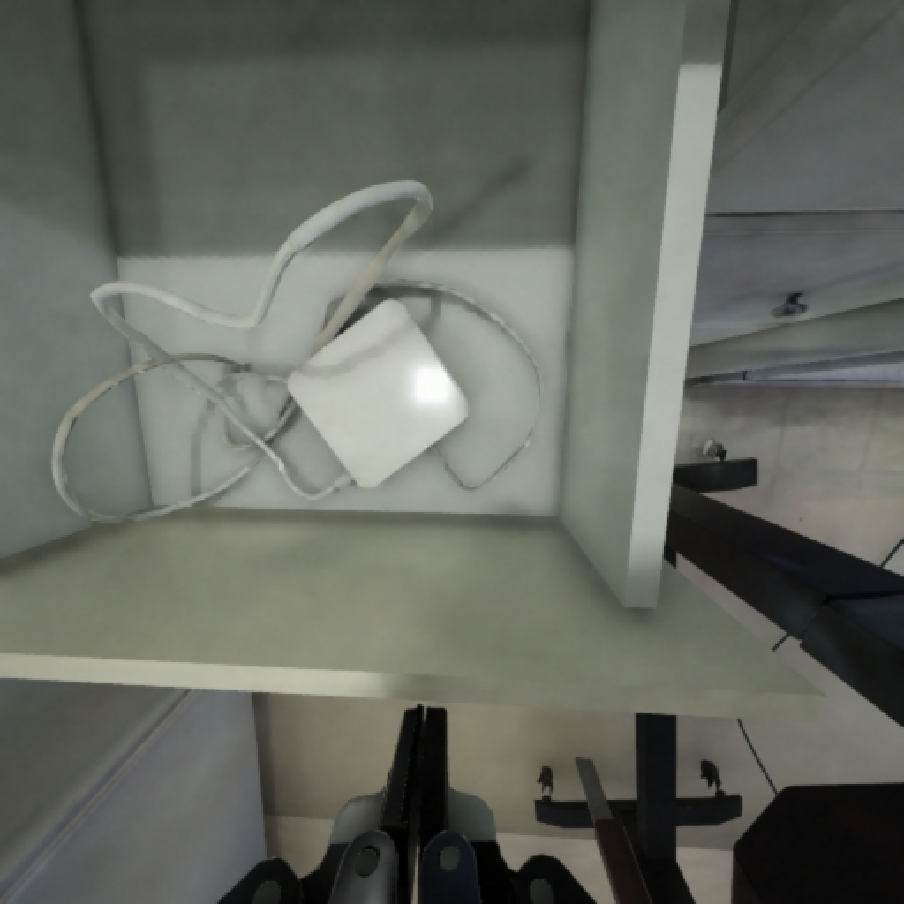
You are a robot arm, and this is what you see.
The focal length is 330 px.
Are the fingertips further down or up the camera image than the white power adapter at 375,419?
down
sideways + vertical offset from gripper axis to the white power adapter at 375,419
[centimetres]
left: 3.4; up: 11.1
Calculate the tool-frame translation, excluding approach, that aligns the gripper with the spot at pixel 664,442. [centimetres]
right: 8.3; up: 10.1
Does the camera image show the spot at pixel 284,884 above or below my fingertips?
below
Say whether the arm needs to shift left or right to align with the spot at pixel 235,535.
left
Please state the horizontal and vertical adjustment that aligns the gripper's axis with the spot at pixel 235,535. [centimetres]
left: 12.4; up: 4.0
